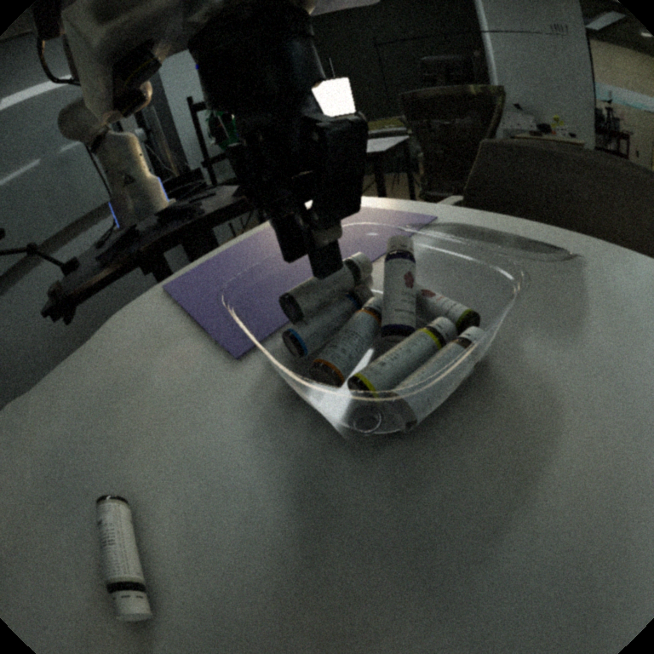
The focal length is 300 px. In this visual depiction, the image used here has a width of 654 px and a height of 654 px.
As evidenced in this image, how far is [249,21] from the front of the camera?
91mm

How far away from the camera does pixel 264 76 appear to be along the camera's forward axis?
112 millimetres

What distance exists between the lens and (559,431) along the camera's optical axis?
12.9 cm

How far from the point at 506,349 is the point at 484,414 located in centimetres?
5.8

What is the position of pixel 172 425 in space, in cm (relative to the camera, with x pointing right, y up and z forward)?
(-11.6, -7.4, 19.8)

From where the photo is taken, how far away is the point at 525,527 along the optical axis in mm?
98

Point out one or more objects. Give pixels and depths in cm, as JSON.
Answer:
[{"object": "bottle", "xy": [324, 366], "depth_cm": 17.8}, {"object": "office chair", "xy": [453, 117], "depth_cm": 103.5}]

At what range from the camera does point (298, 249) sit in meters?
0.23

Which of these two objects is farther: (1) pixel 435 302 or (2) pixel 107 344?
(2) pixel 107 344

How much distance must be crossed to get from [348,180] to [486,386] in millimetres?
145

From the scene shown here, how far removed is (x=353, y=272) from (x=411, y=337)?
2.95 inches

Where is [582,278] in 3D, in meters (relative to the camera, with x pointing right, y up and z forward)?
(0.252, 0.048, 0.221)

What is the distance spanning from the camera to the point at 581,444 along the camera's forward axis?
0.12 m

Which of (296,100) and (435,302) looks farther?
(435,302)

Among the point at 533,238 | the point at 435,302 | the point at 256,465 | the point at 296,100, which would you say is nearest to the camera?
the point at 296,100

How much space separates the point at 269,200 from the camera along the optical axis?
198 mm

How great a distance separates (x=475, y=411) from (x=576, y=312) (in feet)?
0.46

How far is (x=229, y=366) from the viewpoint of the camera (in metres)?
0.24
